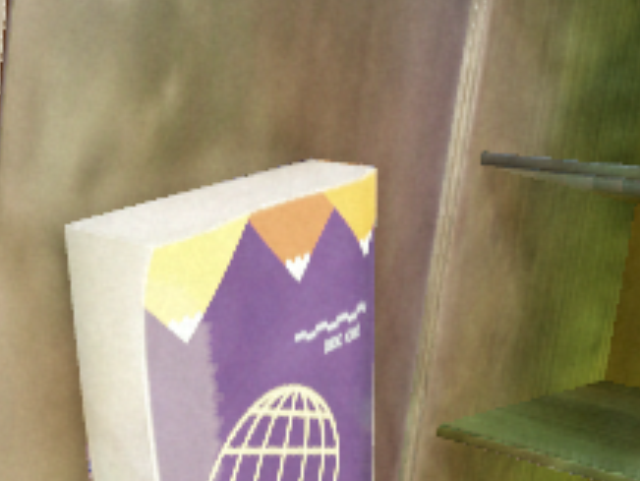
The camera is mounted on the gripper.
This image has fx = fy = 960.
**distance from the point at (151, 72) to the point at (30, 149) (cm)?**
roughly 4 cm

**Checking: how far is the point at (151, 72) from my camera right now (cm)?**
It's 25 cm away.

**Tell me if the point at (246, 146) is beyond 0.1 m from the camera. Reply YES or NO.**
YES

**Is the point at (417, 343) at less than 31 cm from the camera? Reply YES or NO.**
NO

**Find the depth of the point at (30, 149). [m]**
Its depth is about 0.22 m.

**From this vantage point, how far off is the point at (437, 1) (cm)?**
Depth: 37 cm.

